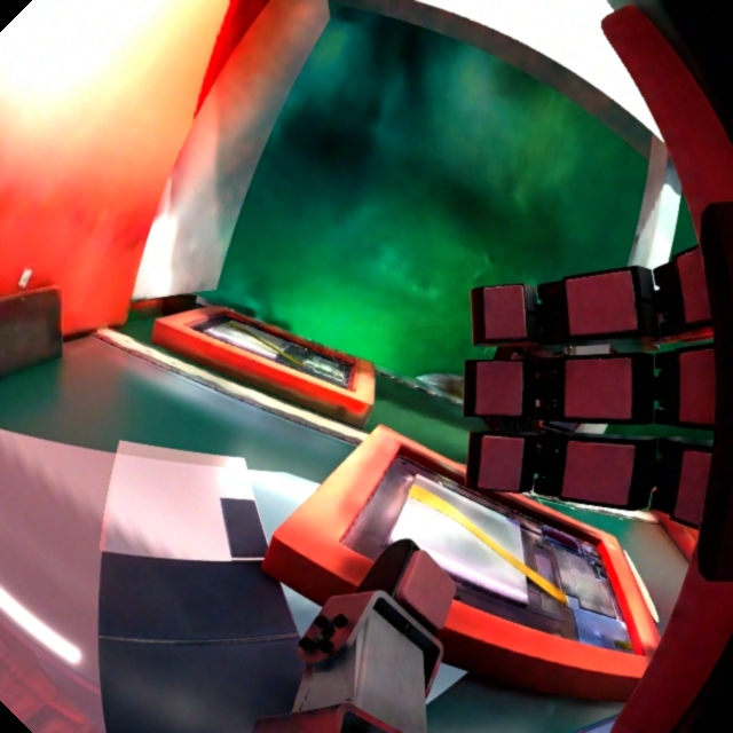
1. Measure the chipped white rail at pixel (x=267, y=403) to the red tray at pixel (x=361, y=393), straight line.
The distance is about 13.1 cm.
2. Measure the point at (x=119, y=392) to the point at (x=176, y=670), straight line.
The distance is about 26.9 cm.
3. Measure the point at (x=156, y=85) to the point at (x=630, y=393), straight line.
The distance is about 50.5 cm.
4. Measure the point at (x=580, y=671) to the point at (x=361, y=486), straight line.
The distance is about 21.1 cm.
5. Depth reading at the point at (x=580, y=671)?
About 12.1 cm.
